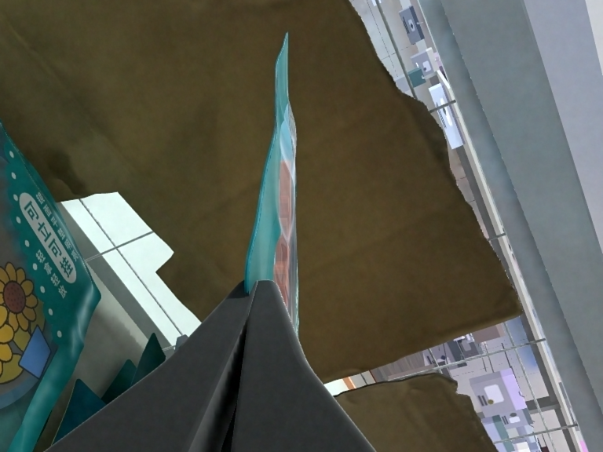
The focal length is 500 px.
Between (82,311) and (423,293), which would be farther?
(423,293)

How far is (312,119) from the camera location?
1.061 feet

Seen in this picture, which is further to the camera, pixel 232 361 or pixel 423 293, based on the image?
pixel 423 293

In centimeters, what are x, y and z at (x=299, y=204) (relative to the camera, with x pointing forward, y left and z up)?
(35.8, 0.1, 1.6)

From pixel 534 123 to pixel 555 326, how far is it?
0.185 m

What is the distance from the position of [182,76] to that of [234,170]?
7.2 cm

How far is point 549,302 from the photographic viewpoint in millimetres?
389

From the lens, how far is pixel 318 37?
296 millimetres

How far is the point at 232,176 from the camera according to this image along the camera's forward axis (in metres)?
0.356

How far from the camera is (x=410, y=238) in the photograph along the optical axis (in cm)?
35.7

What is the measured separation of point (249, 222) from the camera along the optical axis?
1.227 feet

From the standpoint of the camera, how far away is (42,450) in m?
0.322

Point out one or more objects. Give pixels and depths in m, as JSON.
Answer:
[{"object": "teal packet", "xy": [280, 233], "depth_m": 0.138}]

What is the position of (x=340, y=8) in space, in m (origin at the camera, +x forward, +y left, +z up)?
(0.286, -0.022, 0.126)

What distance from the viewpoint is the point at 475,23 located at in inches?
10.90

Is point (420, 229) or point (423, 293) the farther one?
point (423, 293)

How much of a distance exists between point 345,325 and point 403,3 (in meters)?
1.570

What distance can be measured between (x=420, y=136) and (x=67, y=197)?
0.274 meters
